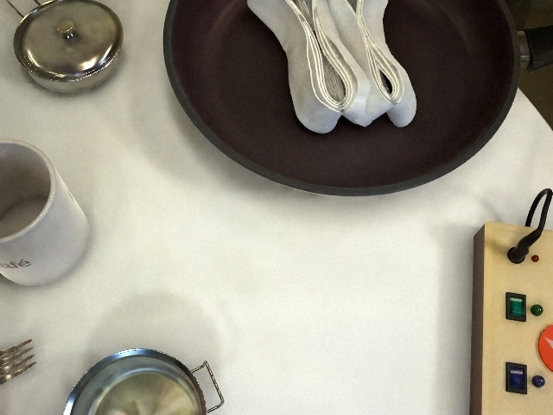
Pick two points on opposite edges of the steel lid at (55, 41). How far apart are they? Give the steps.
Physical size ≈ 9.7 cm
Edges: (17, 41), (122, 41)
Size in the image = 122 - 17 = 105 px
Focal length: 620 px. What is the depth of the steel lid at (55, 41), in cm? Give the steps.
Depth = focal length * physical size / size in the image = 620 * 9.7 / 105 = 57.3 cm
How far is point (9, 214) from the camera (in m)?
0.52
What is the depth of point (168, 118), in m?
0.57
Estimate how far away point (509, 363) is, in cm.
45.5
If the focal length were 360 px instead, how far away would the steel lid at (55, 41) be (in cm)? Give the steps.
Depth = focal length * physical size / size in the image = 360 * 9.7 / 105 = 33.3 cm
